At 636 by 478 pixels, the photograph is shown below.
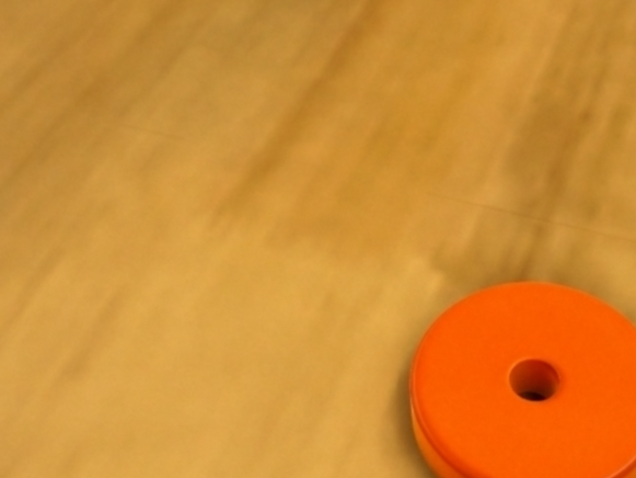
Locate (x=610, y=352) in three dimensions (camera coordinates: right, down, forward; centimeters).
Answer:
(4.4, 1.7, 13.0)

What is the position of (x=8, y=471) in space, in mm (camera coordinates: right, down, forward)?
(-52, 39, 143)

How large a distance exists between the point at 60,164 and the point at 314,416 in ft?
0.283

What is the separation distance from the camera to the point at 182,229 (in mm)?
173

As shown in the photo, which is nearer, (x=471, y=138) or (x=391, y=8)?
(x=471, y=138)

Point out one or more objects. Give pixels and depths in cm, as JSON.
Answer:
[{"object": "orange disc", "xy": [599, 463], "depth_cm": 12.0}]

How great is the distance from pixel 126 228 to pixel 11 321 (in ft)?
0.094

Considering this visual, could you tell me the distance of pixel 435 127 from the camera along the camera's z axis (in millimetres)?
181

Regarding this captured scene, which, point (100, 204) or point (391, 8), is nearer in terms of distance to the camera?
point (100, 204)

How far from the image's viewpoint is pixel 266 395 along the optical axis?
146 millimetres

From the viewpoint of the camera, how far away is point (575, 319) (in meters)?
0.135

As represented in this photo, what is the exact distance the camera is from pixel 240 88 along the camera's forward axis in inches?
7.79

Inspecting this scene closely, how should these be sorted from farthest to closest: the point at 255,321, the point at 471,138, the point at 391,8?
the point at 391,8 → the point at 471,138 → the point at 255,321

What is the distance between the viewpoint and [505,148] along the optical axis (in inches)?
6.88

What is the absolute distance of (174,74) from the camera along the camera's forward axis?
0.205 m

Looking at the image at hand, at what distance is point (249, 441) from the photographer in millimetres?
141

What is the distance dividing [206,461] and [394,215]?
5.9 cm

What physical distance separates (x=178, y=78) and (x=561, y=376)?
0.116 m
